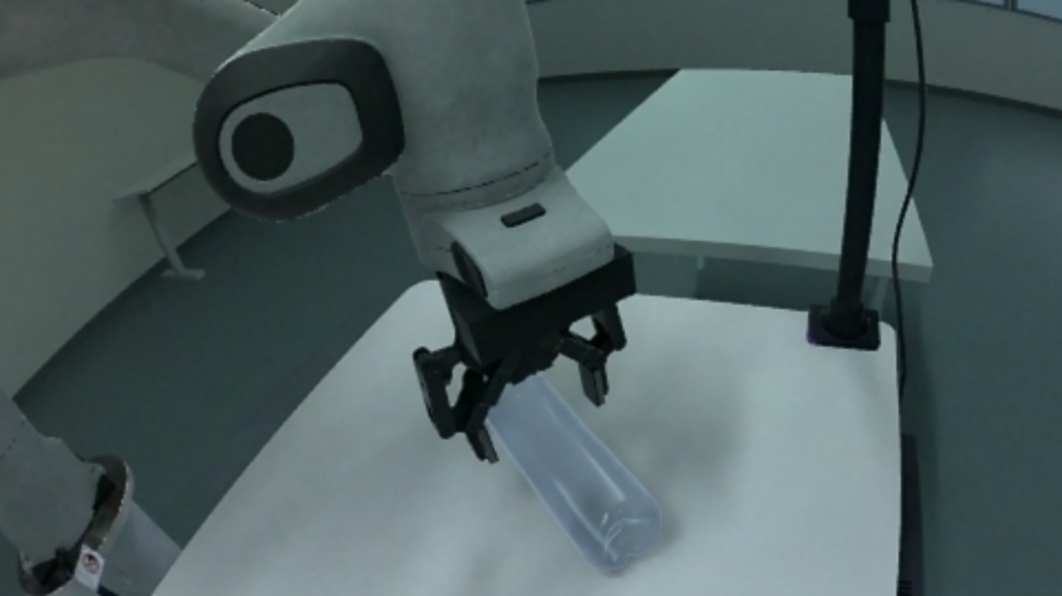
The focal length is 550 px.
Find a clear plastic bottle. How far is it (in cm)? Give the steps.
Location: (561, 447)
Opposite edges: (541, 499), (603, 444)
Size in pixels = sqrt((603 - 541)^2 + (499 - 444)^2) = 83 px
Real size: about 5.9 cm
Distance = focal length * real size / size in pixels = 550 * 5.9 / 83 = 39.1 cm
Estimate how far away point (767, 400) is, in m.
0.47
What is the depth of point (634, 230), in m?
0.74
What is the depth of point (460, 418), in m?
0.36
